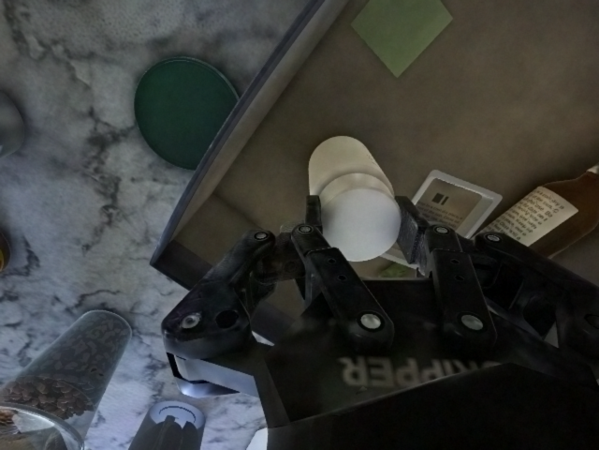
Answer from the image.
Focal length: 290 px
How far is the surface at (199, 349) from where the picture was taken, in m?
0.077
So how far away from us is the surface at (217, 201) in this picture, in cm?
27.1
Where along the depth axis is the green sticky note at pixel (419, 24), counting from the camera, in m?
0.210
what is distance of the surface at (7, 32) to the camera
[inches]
8.6
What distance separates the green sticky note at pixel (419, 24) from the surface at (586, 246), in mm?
226
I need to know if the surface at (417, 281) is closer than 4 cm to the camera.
No
